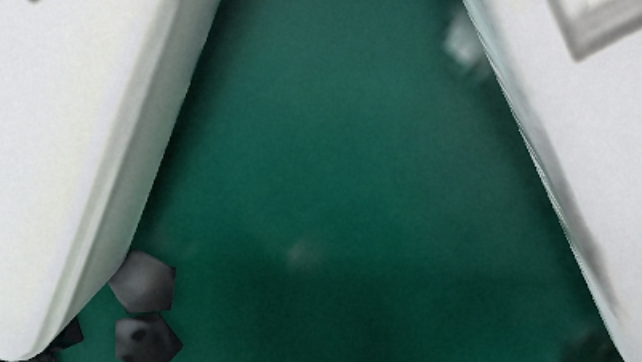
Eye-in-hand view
The estimated depth of the spot at pixel (36,82) from the camera is 8 cm.
The distance from the camera to the spot at pixel (20,63) is 8 cm.
Along the camera's viewing axis, the spot at pixel (52,317) is 10 cm out.
The camera sees the spot at pixel (124,32) at a depth of 8 cm.
The photo places the spot at pixel (604,23) at a depth of 8 cm.
Taking depth into account, the spot at pixel (194,34) and the spot at pixel (604,23) are 8 cm apart.
The distance from the camera to the spot at pixel (138,253) is 14 cm.
The spot at pixel (194,34) sits 11 cm from the camera.
